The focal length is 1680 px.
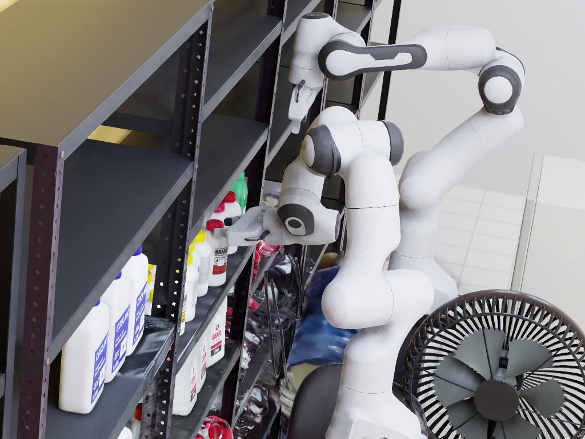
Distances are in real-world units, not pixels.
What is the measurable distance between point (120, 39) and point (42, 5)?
0.753ft

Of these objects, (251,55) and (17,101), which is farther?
(251,55)

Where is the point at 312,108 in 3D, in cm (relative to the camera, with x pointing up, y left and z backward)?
(34.7, -6.2, -527.9)

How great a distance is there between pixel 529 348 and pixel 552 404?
0.541 feet

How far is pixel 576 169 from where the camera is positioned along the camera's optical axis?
4601mm

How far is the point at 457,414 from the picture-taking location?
4198 mm

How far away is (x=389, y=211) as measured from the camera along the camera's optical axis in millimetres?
3443

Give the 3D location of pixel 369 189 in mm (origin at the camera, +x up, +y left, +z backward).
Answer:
(61, -157, -3430)

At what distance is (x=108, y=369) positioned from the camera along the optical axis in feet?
10.318

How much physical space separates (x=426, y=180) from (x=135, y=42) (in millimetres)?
1403

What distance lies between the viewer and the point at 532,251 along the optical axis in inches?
171.98

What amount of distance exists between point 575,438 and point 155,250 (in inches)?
50.12

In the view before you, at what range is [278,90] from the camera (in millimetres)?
5006

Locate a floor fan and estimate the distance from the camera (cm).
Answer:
(482, 410), 409.7 cm

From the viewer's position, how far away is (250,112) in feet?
15.648

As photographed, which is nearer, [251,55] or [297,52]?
[251,55]

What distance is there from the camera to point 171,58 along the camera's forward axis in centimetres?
374.4

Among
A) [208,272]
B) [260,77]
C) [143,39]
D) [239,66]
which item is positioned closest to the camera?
[143,39]
